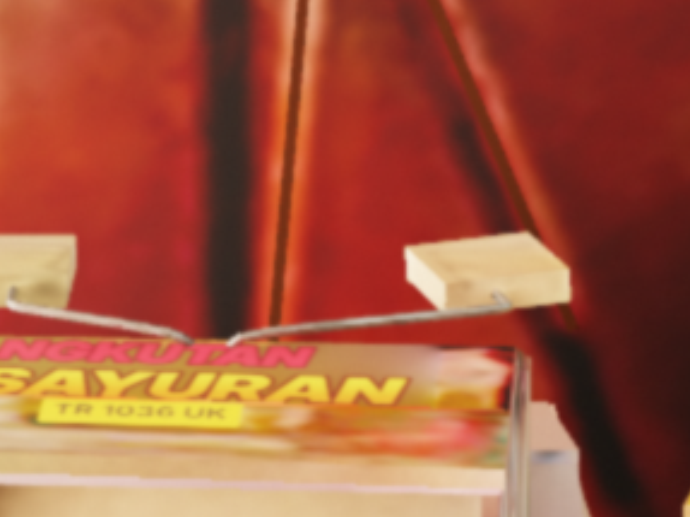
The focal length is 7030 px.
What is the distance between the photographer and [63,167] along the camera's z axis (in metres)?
1.32

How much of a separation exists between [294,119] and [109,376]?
195 mm

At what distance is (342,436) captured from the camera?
108.3 cm

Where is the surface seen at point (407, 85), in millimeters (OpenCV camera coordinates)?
(11, -32, 1293)

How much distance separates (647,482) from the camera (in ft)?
4.32

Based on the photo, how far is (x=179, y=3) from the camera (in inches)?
51.08

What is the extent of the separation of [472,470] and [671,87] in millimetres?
221

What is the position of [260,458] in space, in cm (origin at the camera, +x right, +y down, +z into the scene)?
(-1.3, 3.1, 107.6)

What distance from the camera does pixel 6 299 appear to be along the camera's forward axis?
1.14 meters

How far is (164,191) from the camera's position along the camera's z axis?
4.312 ft

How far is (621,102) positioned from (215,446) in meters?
0.22

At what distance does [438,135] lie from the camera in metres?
1.30

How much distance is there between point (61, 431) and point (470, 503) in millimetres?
67

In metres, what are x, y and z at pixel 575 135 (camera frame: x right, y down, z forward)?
(0.042, -0.022, 1.289)

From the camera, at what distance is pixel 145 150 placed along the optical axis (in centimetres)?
131.2

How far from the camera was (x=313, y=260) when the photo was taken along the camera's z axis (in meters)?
1.31

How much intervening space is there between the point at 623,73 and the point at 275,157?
0.229 feet
